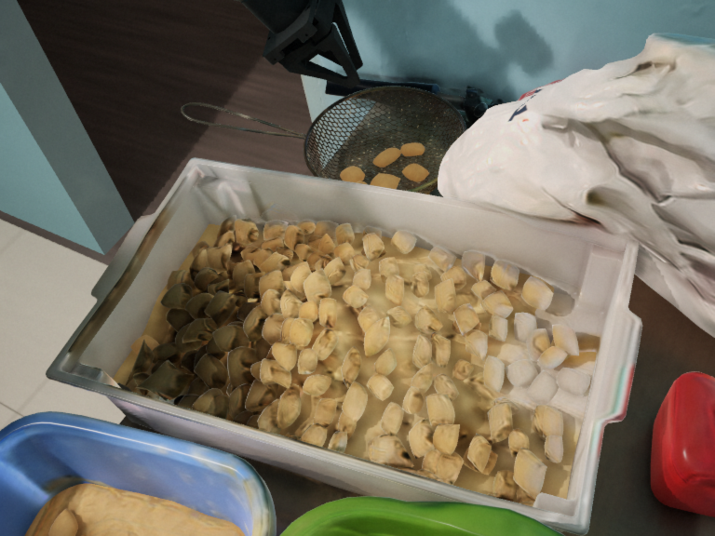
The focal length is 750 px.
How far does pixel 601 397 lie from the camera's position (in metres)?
0.597

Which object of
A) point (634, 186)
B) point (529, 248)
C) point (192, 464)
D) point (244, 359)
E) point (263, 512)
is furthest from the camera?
point (529, 248)

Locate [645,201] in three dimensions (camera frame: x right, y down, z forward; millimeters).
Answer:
(255, -59, 661)

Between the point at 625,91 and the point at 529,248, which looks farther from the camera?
the point at 529,248

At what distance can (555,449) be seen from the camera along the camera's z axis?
2.102ft

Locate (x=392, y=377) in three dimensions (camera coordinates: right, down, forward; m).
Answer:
(0.033, 0.102, 0.695)

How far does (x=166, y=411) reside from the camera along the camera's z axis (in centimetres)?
64.7

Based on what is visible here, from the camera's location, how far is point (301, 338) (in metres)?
0.684

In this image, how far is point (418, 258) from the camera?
31.77 inches

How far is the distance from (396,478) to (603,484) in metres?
0.203

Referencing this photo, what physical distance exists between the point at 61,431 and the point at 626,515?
0.485 meters

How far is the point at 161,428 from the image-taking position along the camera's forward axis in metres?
0.729

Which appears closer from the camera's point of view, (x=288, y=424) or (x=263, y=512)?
(x=263, y=512)

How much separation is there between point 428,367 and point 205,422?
20.7 cm

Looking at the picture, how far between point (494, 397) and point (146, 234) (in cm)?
39.4

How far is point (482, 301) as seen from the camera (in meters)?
0.762

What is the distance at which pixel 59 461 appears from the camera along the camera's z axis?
2.177 ft

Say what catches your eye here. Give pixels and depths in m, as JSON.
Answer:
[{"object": "blue tub", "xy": [43, 449], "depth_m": 0.654}, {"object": "tan pillow-shaped food", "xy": [370, 252], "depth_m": 0.774}]
